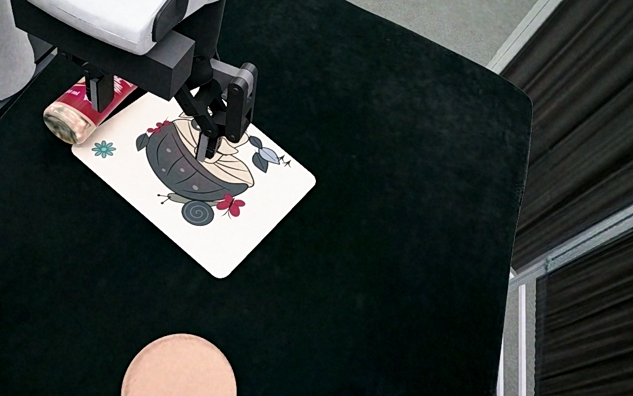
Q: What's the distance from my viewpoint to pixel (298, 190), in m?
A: About 0.737 m
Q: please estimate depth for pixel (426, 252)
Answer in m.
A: About 0.751 m
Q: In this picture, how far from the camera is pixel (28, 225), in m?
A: About 0.615 m
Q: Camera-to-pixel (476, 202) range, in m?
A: About 0.821 m
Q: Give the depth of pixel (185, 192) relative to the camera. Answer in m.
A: About 0.688 m
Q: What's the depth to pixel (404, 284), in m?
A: About 0.717 m
